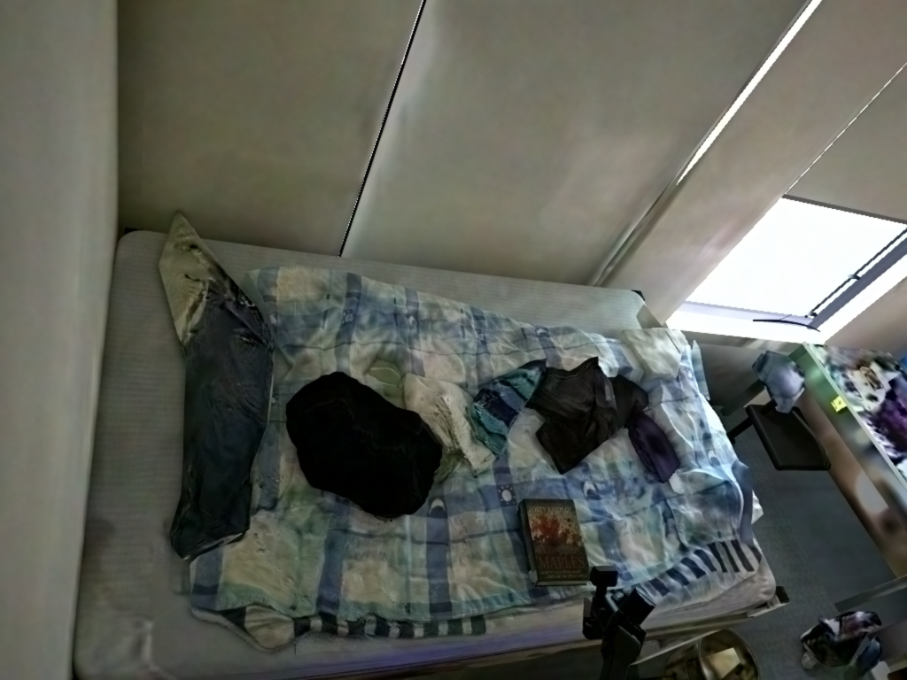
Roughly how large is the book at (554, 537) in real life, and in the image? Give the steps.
Actual span ≈ 24.3 cm
Opposite edges: (547, 499), (563, 586)
Apparent span = √((563 − 547)² + (586 − 499)²) = 88 px
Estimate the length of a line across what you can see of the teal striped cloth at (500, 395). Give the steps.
Actual span ≈ 15.3 cm
Opposite edges: (482, 386), (523, 407)
Apparent span = √((523 − 482)² + (407 − 386)²) = 46 px
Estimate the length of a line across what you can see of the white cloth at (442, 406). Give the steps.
Actual span ≈ 36.8 cm
Opposite edges: (414, 374), (491, 463)
Apparent span = √((491 − 414)² + (463 − 374)²) = 118 px
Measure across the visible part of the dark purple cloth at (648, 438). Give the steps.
Actual span ≈ 25.8 cm
Opposite edges: (635, 415), (670, 477)
Apparent span = √((670 − 635)² + (477 − 415)²) = 71 px
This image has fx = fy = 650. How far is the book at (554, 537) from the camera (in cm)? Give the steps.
Depth = focal length × actual span ÷ apparent span = 650 × 24.3 ÷ 88 = 179.5 cm
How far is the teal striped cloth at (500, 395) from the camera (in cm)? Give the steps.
Depth = focal length × actual span ÷ apparent span = 650 × 15.3 ÷ 46 = 216.2 cm
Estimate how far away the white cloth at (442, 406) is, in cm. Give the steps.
Depth = focal length × actual span ÷ apparent span = 650 × 36.8 ÷ 118 = 202.7 cm
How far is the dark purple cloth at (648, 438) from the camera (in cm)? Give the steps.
Depth = focal length × actual span ÷ apparent span = 650 × 25.8 ÷ 71 = 236.2 cm
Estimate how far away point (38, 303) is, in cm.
75.8
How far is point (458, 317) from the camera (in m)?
2.279
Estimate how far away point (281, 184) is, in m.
2.188
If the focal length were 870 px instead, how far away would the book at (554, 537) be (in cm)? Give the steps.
Depth = focal length × actual span ÷ apparent span = 870 × 24.3 ÷ 88 = 240.2 cm
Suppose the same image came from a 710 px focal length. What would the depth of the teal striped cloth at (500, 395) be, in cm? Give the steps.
Depth = focal length × actual span ÷ apparent span = 710 × 15.3 ÷ 46 = 236.2 cm
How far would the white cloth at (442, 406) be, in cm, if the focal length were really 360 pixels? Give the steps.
Depth = focal length × actual span ÷ apparent span = 360 × 36.8 ÷ 118 = 112.3 cm
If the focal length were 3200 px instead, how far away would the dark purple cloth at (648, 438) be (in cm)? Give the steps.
Depth = focal length × actual span ÷ apparent span = 3200 × 25.8 ÷ 71 = 1162.8 cm
